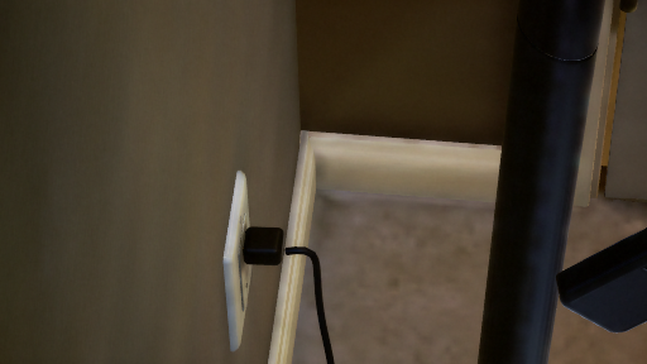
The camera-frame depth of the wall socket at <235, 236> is 63.4 in.
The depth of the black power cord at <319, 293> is 65.6 in.
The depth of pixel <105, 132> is 44.0 in.
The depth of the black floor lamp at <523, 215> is 23.2 in.
